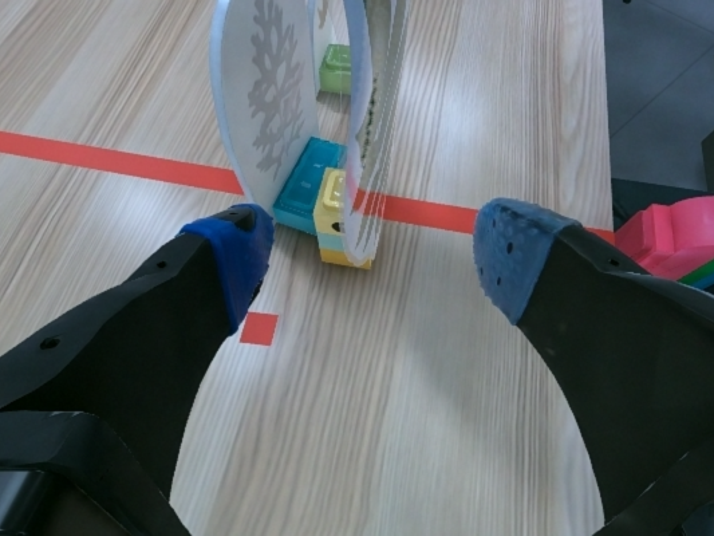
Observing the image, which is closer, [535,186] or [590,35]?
[535,186]

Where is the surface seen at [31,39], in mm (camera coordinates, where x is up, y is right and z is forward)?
(212, -303, 373)

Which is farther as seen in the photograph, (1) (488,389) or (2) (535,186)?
(2) (535,186)

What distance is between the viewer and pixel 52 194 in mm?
298

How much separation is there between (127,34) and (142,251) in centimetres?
23.4

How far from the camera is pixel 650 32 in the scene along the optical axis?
1.464 m

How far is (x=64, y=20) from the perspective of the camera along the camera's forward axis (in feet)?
1.259

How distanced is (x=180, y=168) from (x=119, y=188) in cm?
4.6

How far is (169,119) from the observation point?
0.328 metres

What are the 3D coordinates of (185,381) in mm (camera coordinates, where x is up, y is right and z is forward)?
(-24, -36, 86)

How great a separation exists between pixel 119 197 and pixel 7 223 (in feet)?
0.266

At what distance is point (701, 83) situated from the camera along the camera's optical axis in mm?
1359

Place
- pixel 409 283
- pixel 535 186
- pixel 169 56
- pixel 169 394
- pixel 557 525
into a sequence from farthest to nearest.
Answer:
pixel 169 56 → pixel 535 186 → pixel 409 283 → pixel 557 525 → pixel 169 394

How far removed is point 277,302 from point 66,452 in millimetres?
225

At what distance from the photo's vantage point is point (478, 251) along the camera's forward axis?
0.376 ft

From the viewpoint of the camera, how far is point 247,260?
0.100 meters

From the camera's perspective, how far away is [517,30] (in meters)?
0.365
